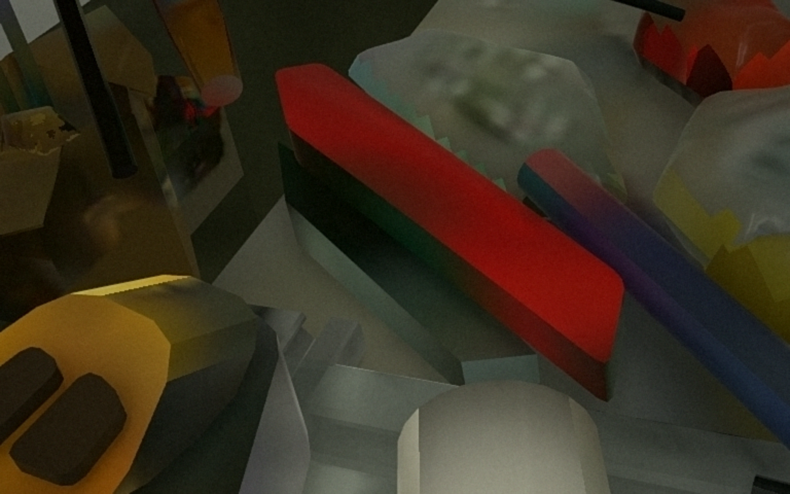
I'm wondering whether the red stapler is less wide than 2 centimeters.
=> no
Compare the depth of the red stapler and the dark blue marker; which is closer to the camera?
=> the dark blue marker
